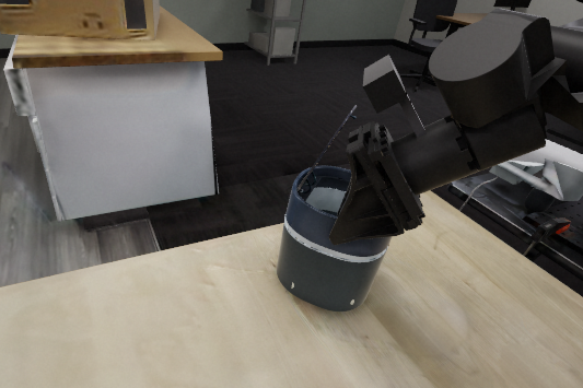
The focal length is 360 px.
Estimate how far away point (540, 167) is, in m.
0.786
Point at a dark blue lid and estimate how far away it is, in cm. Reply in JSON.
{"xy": [299, 208], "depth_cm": 42.2}
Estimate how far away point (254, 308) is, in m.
0.467
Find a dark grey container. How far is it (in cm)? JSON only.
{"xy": [334, 280], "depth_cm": 43.8}
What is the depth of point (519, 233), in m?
0.693
